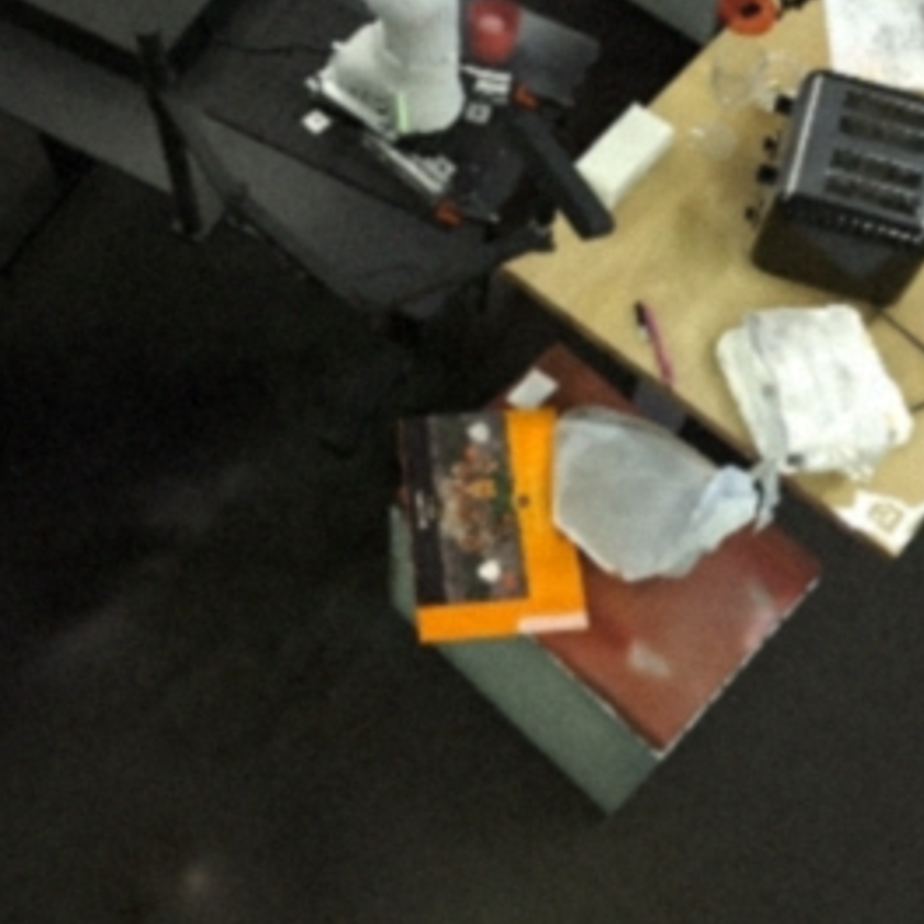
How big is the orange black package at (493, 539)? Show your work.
Actual size ≈ 35.5 cm
Edge pixels: (482, 413), (503, 636)
Size in the image = √((503 - 482)² + (636 - 413)²) = 224 px
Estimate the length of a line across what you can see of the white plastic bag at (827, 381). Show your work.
Actual size ≈ 24.2 cm
Edge pixels: (805, 308), (854, 465)
Size in the image = √((854 - 805)² + (465 - 308)²) = 164 px
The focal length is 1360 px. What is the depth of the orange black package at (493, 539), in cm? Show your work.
Depth = focal length × actual size / size in the image = 1360 × 35.5 / 224 = 215.5 cm
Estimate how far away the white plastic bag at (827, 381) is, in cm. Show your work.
Depth = focal length × actual size / size in the image = 1360 × 24.2 / 164 = 200.7 cm
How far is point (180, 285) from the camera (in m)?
2.929
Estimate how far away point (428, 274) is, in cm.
158.2
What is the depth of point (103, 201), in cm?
302.2
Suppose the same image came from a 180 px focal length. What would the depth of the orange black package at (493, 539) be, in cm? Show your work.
Depth = focal length × actual size / size in the image = 180 × 35.5 / 224 = 28.5 cm
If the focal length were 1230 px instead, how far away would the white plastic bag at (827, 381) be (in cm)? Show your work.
Depth = focal length × actual size / size in the image = 1230 × 24.2 / 164 = 181.5 cm
